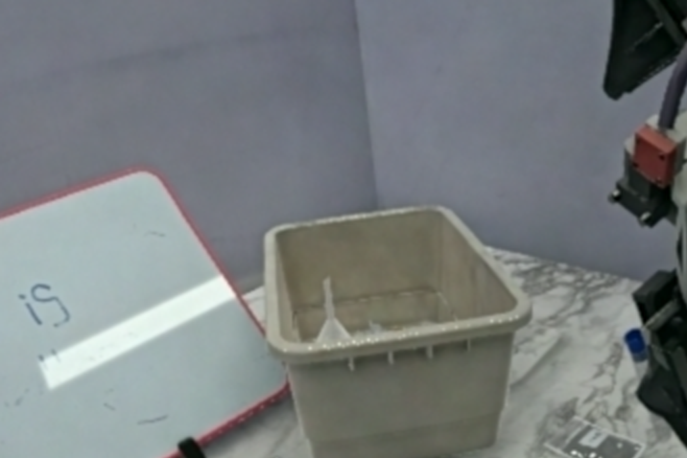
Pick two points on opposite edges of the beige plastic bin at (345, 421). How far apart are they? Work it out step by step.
Actual size ≈ 20.3 cm
Opposite edges: (270, 355), (532, 318)
Size in pixels = √((532 − 270)² + (355 − 318)²) = 265 px
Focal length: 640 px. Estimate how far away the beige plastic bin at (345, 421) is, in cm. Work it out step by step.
Distance from the camera = focal length × actual size ÷ size in pixels = 640 × 20.3 ÷ 265 = 49.0 cm
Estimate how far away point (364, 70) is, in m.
1.065
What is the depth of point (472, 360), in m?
0.488
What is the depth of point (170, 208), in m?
0.691
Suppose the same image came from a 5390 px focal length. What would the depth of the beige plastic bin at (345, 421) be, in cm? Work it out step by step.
Distance from the camera = focal length × actual size ÷ size in pixels = 5390 × 20.3 ÷ 265 = 412.9 cm
